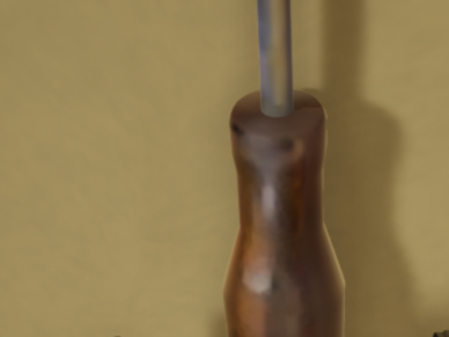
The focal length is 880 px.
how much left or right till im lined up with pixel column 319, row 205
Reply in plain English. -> For pixel column 319, row 205: 0.7 centimetres right.
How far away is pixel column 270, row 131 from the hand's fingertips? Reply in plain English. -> 3.7 centimetres away.
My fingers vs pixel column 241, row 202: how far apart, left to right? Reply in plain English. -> From here, 0.5 centimetres left.
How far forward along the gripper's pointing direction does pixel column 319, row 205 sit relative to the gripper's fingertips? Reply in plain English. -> Approx. 0.8 centimetres.
